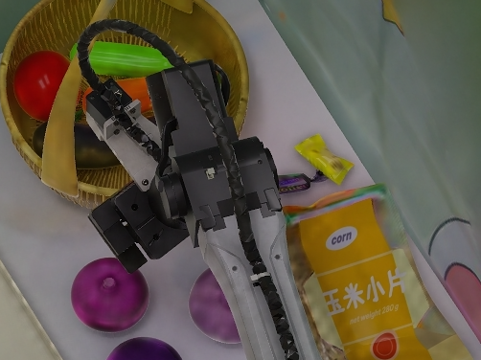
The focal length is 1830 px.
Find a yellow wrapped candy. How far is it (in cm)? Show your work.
Location: (330, 161)
Endpoints: (304, 140), (345, 175)
Size in pixels = √((345 − 304)² + (175 − 140)²) = 54 px
True size ≈ 5.5 cm
Depth = focal length × true size ÷ size in pixels = 1830 × 5.5 ÷ 54 = 186.4 cm
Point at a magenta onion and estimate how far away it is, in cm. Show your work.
Location: (102, 281)
Endpoints: (74, 278), (144, 313)
Size in pixels = √((144 − 74)² + (313 − 278)²) = 78 px
True size ≈ 7.6 cm
Depth = focal length × true size ÷ size in pixels = 1830 × 7.6 ÷ 78 = 178.3 cm
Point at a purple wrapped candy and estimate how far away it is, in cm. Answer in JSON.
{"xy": [285, 183], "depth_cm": 185.3}
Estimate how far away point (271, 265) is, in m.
1.34
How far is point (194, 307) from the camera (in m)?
1.76
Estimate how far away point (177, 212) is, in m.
1.38
